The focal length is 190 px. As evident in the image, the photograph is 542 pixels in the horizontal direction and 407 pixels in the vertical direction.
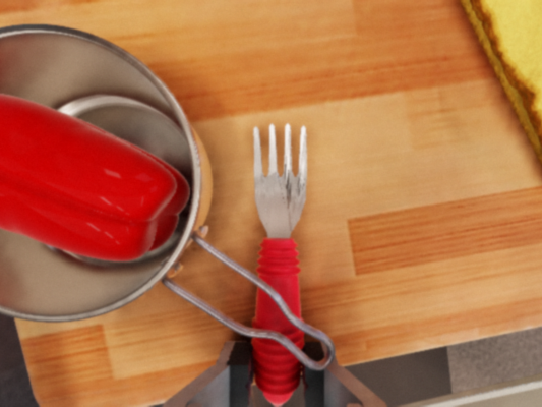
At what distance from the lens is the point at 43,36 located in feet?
0.23

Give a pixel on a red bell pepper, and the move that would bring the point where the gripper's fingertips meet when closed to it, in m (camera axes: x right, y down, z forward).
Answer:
(110, 207), offset (-0.053, -0.077, -0.038)

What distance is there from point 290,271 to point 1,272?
0.11 metres

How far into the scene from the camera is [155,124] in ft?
0.33

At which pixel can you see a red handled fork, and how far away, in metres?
(279, 223), 0.095 metres

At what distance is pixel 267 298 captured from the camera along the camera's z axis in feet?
0.29

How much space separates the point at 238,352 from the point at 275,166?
9.0cm

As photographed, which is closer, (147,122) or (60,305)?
(60,305)

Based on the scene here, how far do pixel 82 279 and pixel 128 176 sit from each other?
0.07m

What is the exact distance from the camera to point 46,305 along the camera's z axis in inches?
3.09

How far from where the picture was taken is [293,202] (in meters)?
0.10

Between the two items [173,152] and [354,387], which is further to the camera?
[173,152]

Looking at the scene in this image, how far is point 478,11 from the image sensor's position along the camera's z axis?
88mm

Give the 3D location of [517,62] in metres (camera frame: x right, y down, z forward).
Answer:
(0.122, -0.069, 0.084)

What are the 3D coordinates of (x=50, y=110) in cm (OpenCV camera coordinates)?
(-7.2, -3.1, 7.0)

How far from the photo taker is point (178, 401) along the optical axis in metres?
0.07

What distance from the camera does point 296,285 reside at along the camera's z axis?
0.09 metres

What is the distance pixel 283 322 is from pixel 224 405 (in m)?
0.04
